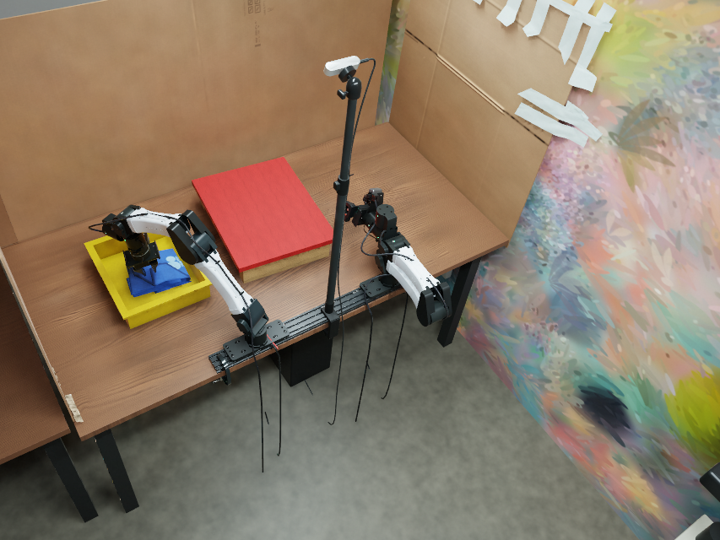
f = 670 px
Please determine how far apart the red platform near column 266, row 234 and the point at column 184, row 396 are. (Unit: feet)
Approx. 3 feet.
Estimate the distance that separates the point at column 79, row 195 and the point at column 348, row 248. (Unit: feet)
Approx. 3 feet.
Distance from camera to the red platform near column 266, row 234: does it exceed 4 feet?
Yes.
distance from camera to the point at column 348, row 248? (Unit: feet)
Approx. 8 feet.
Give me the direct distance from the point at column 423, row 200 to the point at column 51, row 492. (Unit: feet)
Approx. 6 feet.
